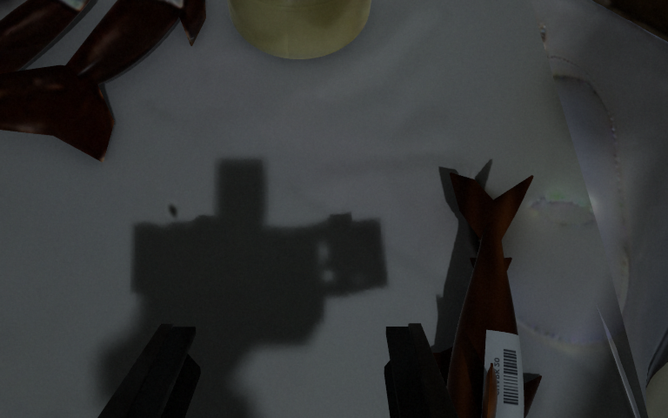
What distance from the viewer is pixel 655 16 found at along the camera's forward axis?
15.48 inches

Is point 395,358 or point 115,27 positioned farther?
point 115,27

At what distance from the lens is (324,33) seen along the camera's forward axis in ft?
1.11

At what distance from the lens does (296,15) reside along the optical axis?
31.9cm

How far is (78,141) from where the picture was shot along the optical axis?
31.1cm

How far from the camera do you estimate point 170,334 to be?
0.543 feet

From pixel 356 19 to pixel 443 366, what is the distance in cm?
23.1

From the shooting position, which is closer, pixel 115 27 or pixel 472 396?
pixel 472 396

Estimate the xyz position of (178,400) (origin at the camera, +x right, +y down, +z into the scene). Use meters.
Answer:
(-0.048, 0.059, 0.157)

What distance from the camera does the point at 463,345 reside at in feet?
0.84

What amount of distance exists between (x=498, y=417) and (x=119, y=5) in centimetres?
32.6

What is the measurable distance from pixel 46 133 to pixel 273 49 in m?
0.15

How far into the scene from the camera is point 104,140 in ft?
1.05

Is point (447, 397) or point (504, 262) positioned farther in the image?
point (504, 262)

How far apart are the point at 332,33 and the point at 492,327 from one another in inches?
8.43

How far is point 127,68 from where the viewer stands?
1.109 ft

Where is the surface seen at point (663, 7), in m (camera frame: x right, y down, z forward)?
(0.249, -0.152, 0.385)
